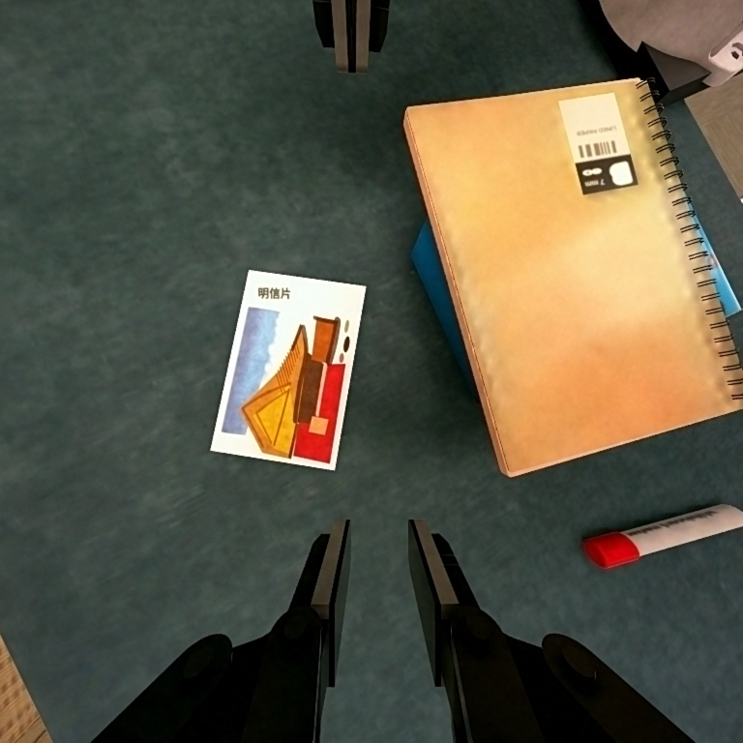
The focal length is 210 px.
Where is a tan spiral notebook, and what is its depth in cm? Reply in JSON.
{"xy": [616, 254], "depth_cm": 12.5}
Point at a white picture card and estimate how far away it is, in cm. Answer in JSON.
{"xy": [274, 414], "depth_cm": 16.6}
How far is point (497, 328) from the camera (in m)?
0.118
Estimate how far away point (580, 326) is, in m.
0.121
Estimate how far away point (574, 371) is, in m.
0.120
